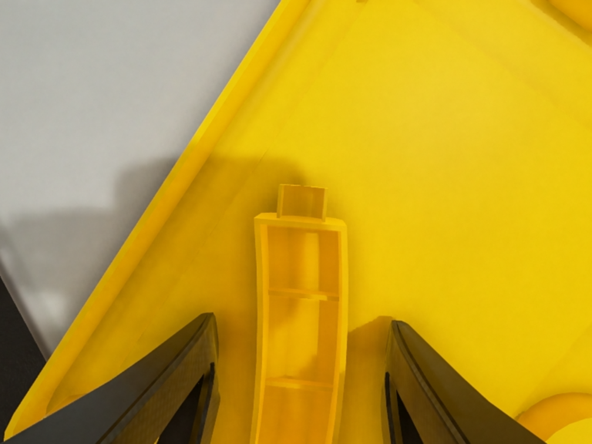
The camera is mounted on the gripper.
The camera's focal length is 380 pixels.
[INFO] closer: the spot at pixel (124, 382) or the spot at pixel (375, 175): the spot at pixel (124, 382)
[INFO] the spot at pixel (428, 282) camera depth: 9.8 cm
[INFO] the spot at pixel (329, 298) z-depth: 9.3 cm
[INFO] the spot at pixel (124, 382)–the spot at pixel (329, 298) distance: 4.8 cm
